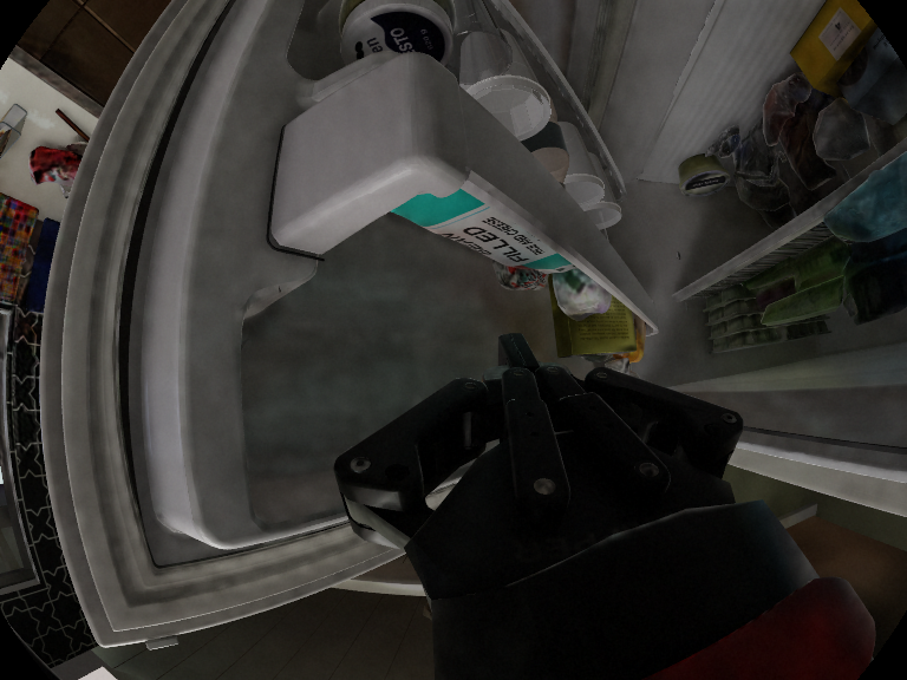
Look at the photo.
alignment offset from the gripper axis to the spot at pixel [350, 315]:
left by 9 centimeters / up by 0 centimeters
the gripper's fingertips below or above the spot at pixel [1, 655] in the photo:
above
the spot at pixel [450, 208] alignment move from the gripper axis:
left by 3 centimeters / up by 7 centimeters
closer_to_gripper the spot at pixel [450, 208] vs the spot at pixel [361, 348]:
the spot at pixel [450, 208]
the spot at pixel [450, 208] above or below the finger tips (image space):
above
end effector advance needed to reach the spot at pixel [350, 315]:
5 centimeters
